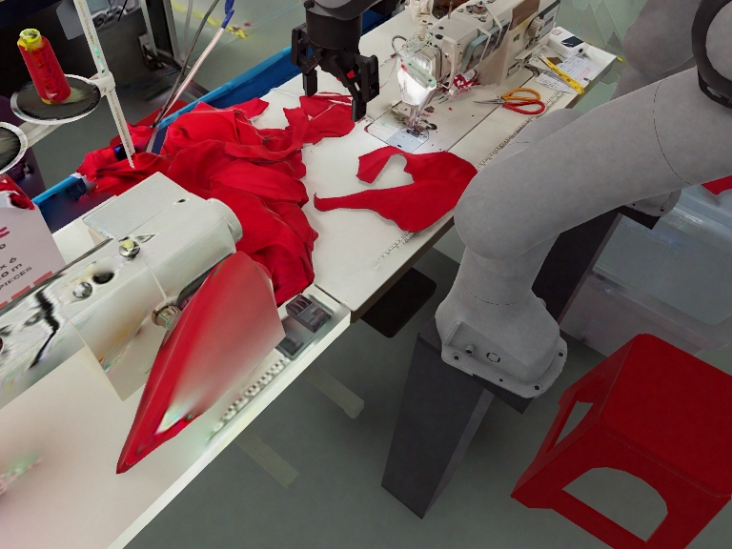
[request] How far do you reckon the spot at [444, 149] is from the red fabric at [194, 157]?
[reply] 53.0 centimetres.
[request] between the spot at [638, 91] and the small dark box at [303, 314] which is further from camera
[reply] The small dark box at [303, 314].
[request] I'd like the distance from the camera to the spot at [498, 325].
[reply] 88.8 centimetres.
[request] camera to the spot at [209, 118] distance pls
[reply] 119.1 centimetres.
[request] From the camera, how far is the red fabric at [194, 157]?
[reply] 110.3 centimetres.
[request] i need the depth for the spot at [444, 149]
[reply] 129.6 centimetres.
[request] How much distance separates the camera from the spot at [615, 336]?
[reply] 182.4 centimetres.
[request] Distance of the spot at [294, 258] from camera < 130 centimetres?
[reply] Yes.
